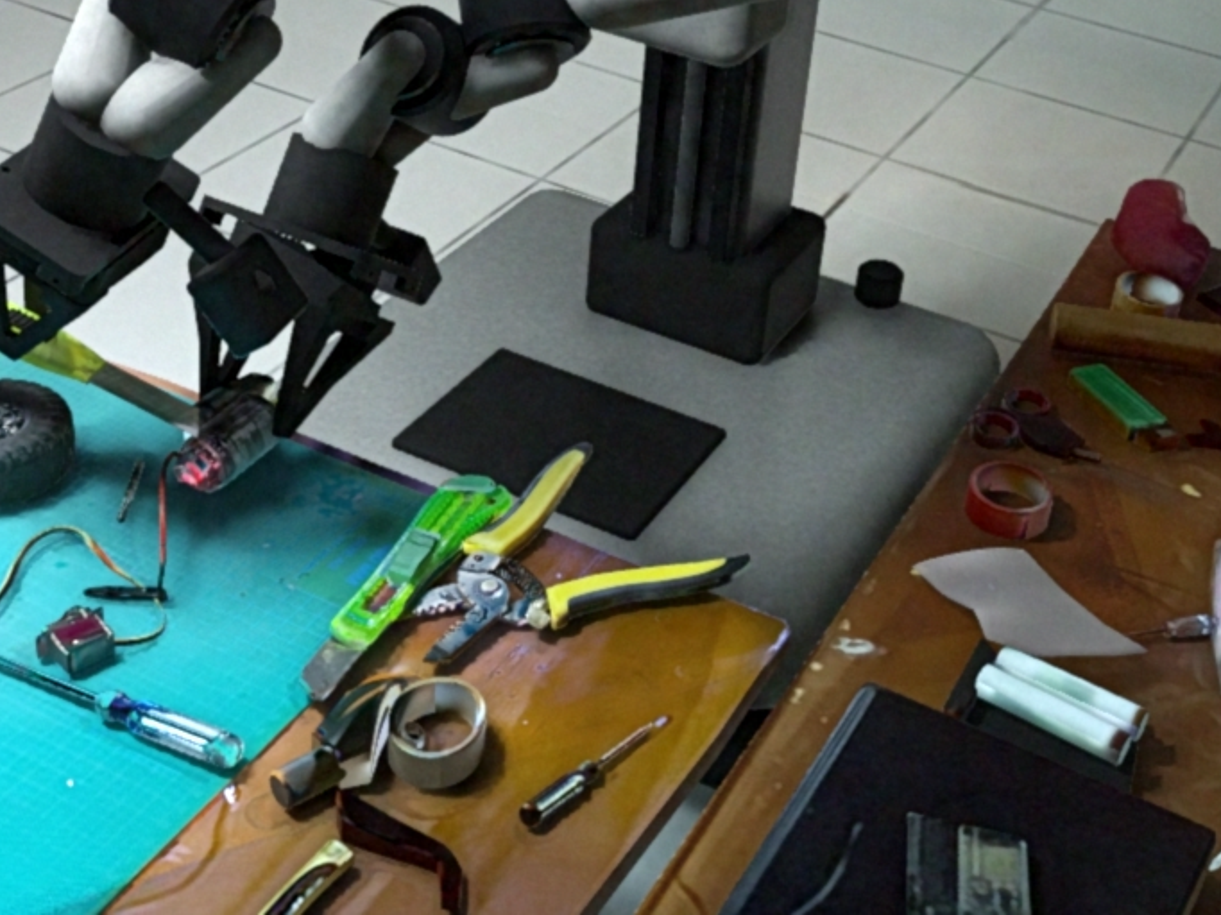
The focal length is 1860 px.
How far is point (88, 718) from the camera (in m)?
0.777
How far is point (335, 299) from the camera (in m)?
0.905
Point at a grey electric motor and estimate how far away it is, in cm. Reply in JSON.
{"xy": [240, 434], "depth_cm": 91.3}
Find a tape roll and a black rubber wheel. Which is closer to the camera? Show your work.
Tape roll: at (419, 702), depth ≈ 79.6 cm
Black rubber wheel: at (13, 453), depth ≈ 87.7 cm
Depths: 79.6 < 87.7
Answer: tape roll
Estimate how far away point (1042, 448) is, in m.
1.035
